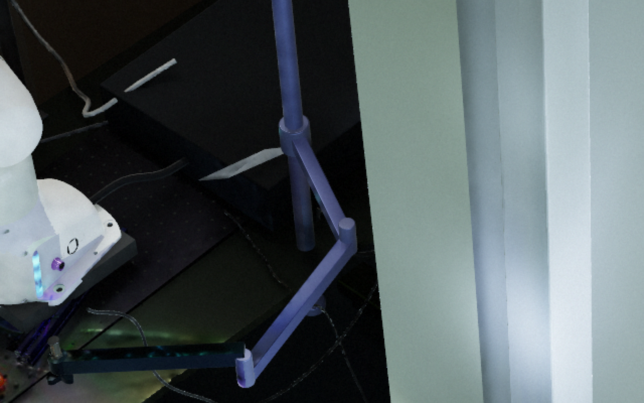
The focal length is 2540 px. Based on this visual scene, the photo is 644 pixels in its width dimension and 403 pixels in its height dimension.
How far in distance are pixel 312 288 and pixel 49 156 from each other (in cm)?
70.2

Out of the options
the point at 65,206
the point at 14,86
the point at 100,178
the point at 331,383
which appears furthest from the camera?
the point at 331,383

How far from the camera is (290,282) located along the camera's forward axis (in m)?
3.504

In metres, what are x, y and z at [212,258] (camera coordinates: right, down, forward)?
(-0.153, 0.080, 3.555)

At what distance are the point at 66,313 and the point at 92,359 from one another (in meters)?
0.401

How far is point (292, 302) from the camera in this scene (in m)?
3.176

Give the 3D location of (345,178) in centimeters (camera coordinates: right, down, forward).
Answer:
(3.4, -3.3, 364.9)

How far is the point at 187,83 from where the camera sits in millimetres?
3705

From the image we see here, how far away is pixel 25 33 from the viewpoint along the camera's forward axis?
4479mm

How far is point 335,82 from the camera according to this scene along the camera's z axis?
3.679m

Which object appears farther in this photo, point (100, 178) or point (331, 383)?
point (331, 383)

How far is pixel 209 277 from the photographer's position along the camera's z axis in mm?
3527

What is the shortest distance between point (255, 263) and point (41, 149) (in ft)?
1.390

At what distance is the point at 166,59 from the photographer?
12.290 feet

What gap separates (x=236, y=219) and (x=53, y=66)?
107.4 cm

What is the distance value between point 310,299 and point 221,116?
53.9cm

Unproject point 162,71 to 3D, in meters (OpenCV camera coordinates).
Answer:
(-0.233, -0.190, 3.708)

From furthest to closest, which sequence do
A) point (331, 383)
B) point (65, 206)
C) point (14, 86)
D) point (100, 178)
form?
point (331, 383), point (100, 178), point (65, 206), point (14, 86)

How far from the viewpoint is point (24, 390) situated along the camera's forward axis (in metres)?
3.397

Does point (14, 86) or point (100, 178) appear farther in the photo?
point (100, 178)

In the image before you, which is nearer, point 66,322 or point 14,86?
point 14,86

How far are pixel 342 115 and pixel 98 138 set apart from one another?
0.380 m

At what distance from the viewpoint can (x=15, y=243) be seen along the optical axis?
3389mm
